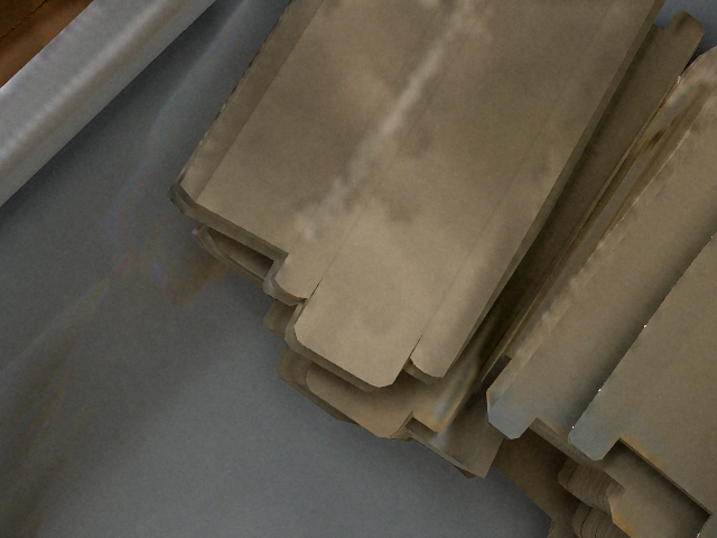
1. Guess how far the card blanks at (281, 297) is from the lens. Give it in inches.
8
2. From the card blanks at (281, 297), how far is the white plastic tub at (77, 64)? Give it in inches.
3
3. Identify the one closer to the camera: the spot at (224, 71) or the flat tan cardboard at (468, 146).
flat tan cardboard at (468, 146)
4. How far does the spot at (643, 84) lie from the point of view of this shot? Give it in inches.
9
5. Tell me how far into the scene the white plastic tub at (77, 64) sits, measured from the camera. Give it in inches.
8
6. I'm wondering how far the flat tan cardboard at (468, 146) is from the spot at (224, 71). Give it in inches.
4
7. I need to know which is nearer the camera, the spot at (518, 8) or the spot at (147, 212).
spot at (518, 8)
